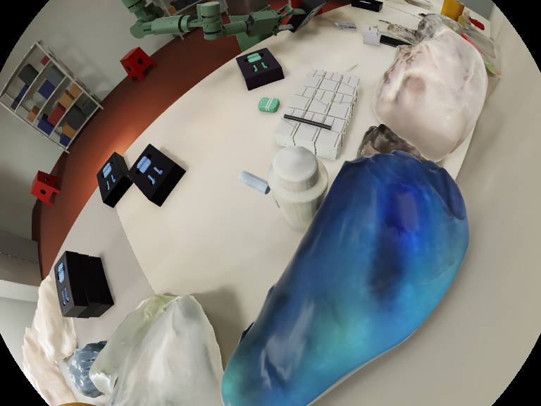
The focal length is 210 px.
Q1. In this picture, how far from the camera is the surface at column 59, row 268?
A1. 35.3 cm

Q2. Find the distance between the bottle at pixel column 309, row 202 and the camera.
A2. 24.9 cm

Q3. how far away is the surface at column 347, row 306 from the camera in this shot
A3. 16.5 cm

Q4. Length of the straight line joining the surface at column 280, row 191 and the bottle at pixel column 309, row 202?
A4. 3.9 cm

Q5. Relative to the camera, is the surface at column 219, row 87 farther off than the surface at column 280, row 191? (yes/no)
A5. yes

